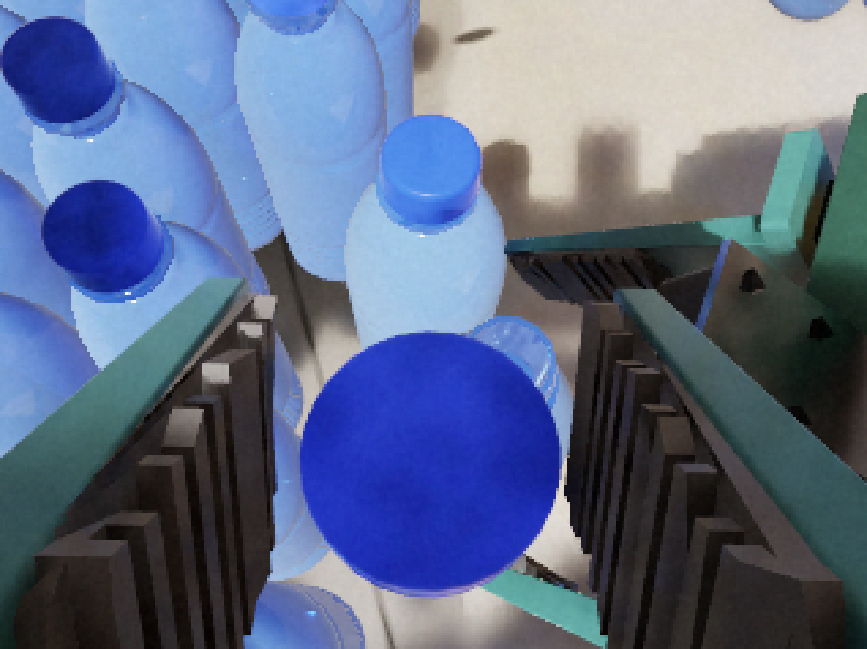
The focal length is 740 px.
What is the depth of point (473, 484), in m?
0.076
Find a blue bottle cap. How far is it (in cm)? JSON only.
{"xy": [451, 410], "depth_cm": 7.9}
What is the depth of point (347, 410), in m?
0.078
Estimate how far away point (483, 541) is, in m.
0.074
